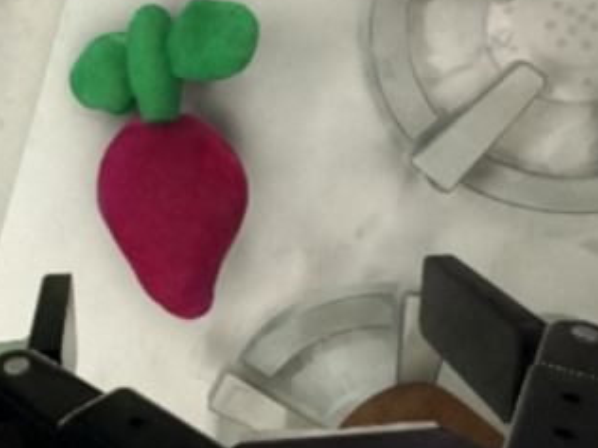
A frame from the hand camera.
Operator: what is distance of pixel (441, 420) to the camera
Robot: 8.2in from the camera.
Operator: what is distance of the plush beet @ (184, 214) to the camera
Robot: 8.1in from the camera.
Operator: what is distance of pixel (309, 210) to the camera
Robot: 10.0in from the camera.
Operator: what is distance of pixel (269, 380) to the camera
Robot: 9.9in from the camera.
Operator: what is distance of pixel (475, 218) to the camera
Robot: 10.1in from the camera.
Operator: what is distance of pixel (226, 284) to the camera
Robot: 10.3in from the camera.
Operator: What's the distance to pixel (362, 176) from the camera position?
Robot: 9.9in.
